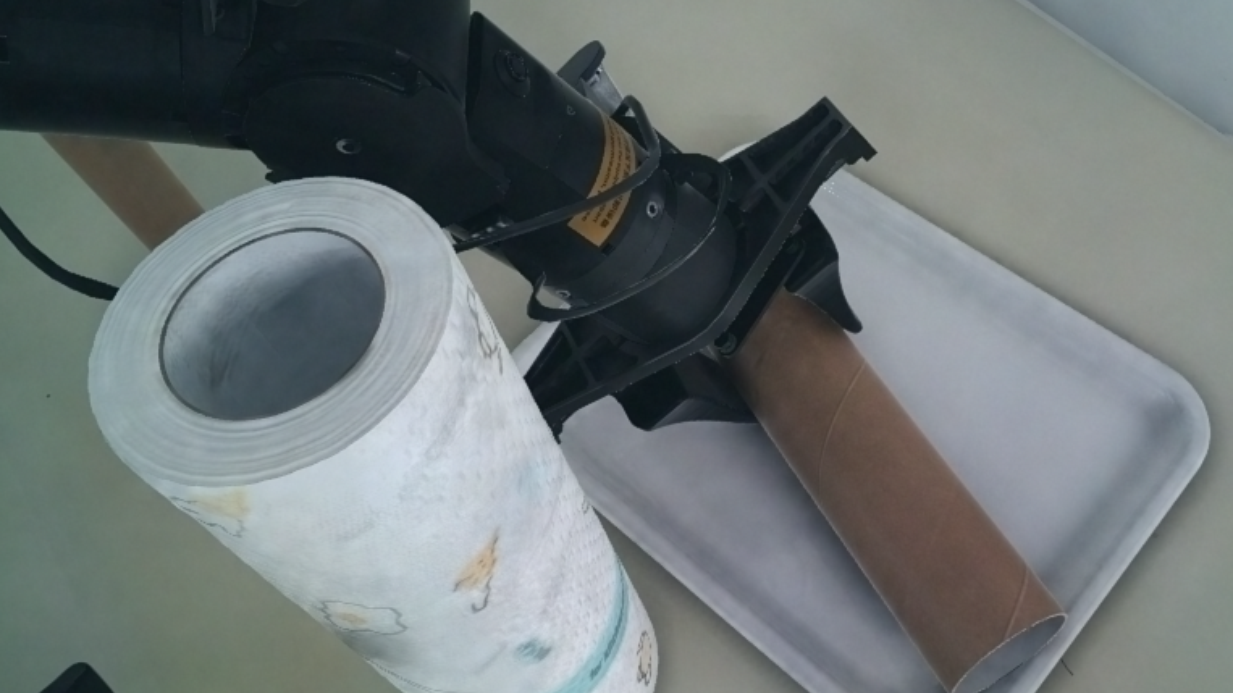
Can I get the width of the white paper towel roll (cm)? Around 8.0 cm
Which of these two is further from the camera: the brown empty cardboard tube, the white paper towel roll? The brown empty cardboard tube
